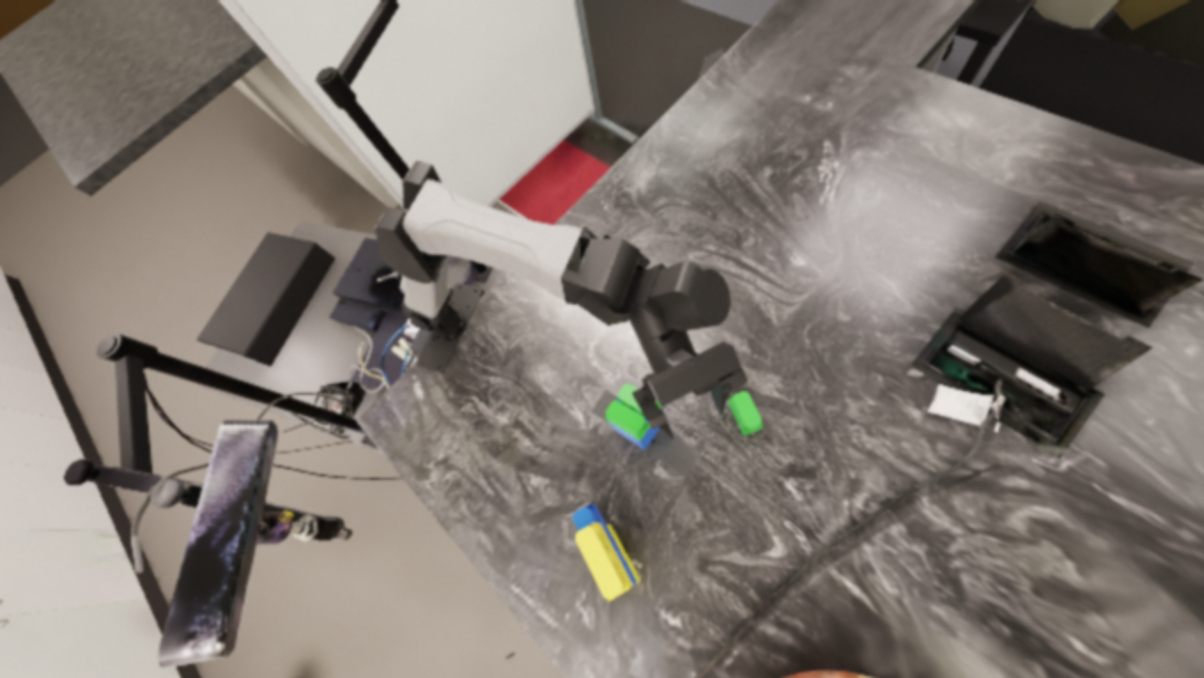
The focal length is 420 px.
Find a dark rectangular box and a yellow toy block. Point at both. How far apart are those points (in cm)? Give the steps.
Dark rectangular box: at (278, 282), depth ≈ 121.9 cm
Yellow toy block: at (594, 540), depth ≈ 55.9 cm
Difference across the image ≈ 106.5 cm
Depth difference = 121.9 - 55.9 = 66.0 cm
Total distance = √(difference across the image² + depth difference²) = √(106.5² + 66.0²) = 125.3 cm
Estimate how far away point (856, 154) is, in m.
0.847
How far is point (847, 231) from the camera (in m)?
0.794
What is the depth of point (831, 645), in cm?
58.5
